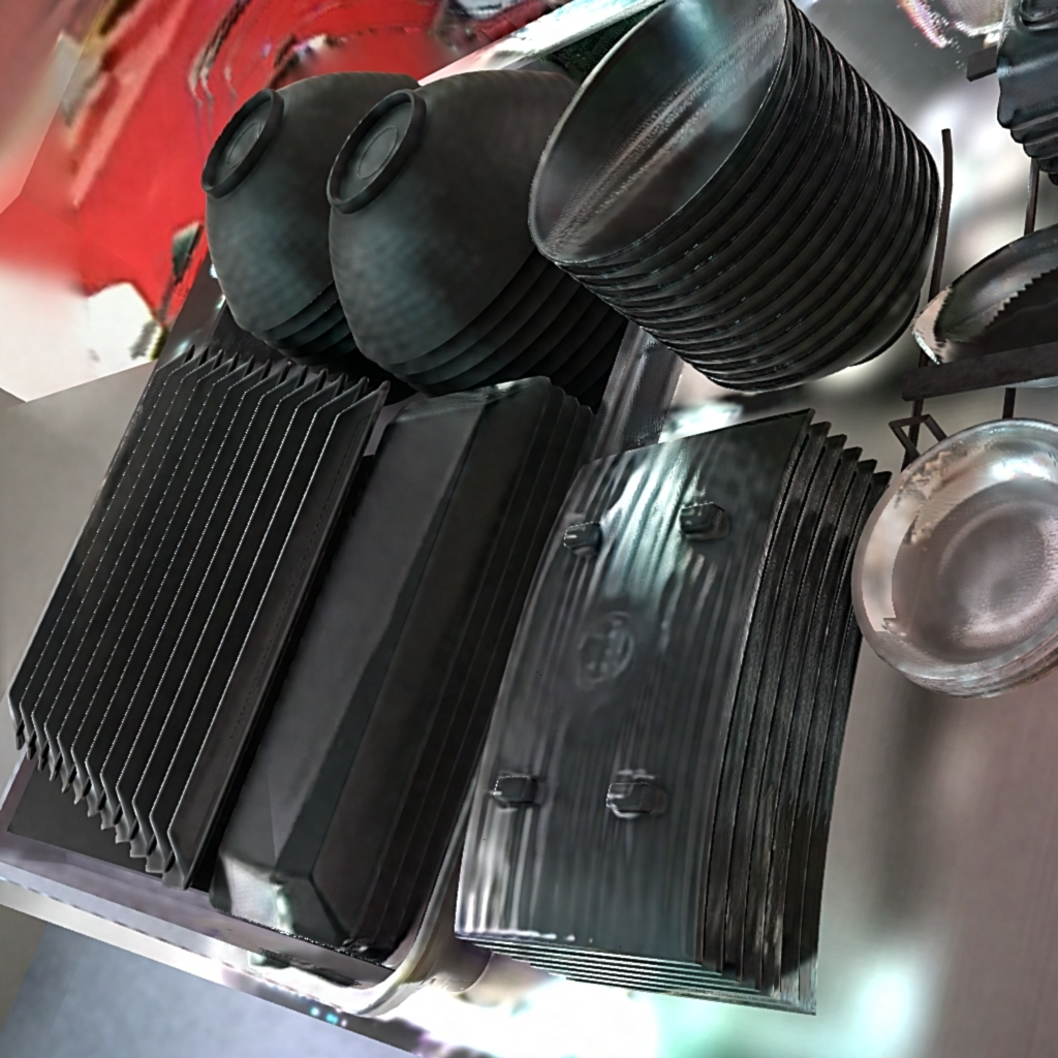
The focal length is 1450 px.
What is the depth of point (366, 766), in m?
0.632
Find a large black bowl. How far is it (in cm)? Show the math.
Position in the image: (411, 177)
Opposite edges: (391, 364), (469, 72)
Apparent size = √((469 - 391)² + (364 - 72)²) = 302 px
Physical size ≈ 15.3 cm
Depth = focal length × physical size / apparent size = 1450 × 15.3 / 302 = 73.5 cm
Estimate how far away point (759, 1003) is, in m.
0.524
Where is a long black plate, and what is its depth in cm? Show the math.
Position in the image: (361, 727)
Opposite edges: (275, 927), (466, 390)
Apparent size = √((466 - 275)² + (927 - 390)²) = 570 px
Physical size ≈ 26.7 cm
Depth = focal length × physical size / apparent size = 1450 × 26.7 / 570 = 67.9 cm
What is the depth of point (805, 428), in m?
0.550
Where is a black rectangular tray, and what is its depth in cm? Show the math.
Position in the image: (581, 699)
Opposite edges: (573, 951), (677, 439)
Apparent size = √((677 - 573)² + (951 - 439)²) = 522 px
Physical size ≈ 20.8 cm
Depth = focal length × physical size / apparent size = 1450 × 20.8 / 522 = 57.8 cm
